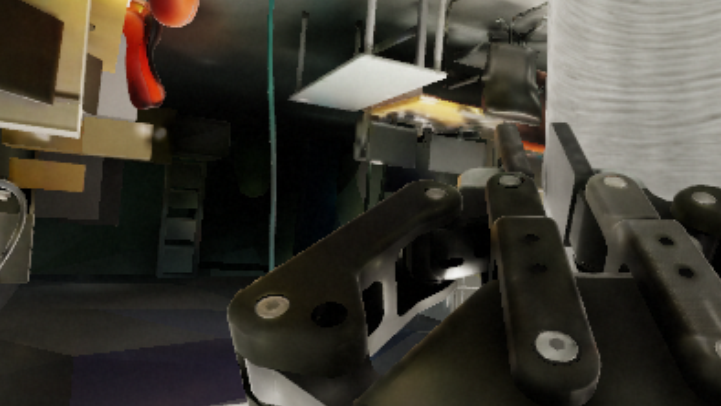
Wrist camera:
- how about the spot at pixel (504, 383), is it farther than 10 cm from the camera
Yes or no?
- No.
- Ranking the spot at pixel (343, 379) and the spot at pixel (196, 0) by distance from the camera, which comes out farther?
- The spot at pixel (196, 0).
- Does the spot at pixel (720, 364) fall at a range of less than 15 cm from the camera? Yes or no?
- Yes.
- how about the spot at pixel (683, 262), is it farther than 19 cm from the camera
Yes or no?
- No.
